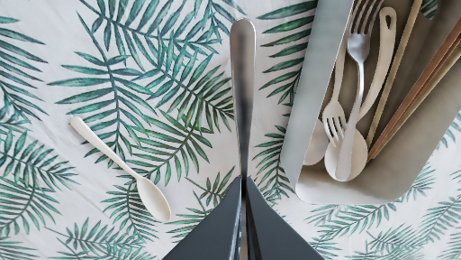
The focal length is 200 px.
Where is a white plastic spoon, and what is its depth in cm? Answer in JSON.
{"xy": [153, 197], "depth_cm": 25.5}
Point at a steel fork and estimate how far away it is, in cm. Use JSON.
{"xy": [360, 46], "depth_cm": 18.7}
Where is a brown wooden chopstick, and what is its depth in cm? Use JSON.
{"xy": [429, 68], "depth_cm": 16.4}
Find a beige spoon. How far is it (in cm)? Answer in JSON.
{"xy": [386, 51], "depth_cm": 17.9}
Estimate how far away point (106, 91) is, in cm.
19.9
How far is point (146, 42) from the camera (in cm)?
18.2
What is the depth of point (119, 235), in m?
0.292
